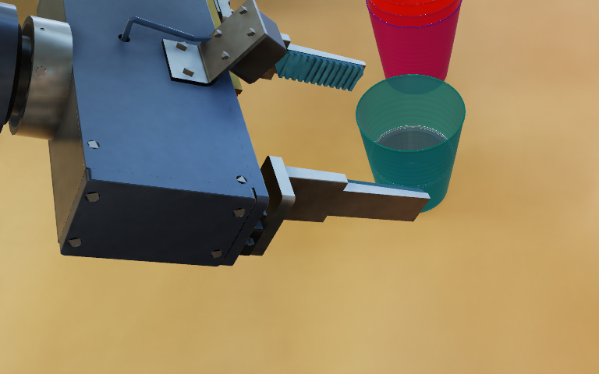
Q1. What's the z-distance of the red plastic cup near x=392, y=19 from the camera? Give it in cm. A rough figure will do.
A1. roughly 65 cm

Q2. Is it the case that the spot at pixel x=575, y=207 lies farther from the camera than the spot at pixel x=225, y=225? Answer yes or no.
A2. yes

Q3. What's the straight distance from the red plastic cup near x=392, y=19 over to the teal plastic cup near x=424, y=111? Give it in cm. A rough figure will do.
A3. roughly 8 cm

Q4. Camera distance of the teal plastic cup near x=424, y=111? Give it in cm. A rough figure will do.
A4. roughly 64 cm

Q5. how far away is the spot at pixel x=53, y=304 from the camera in this shot
Give it in cm. A rough figure will do.
A5. roughly 63 cm

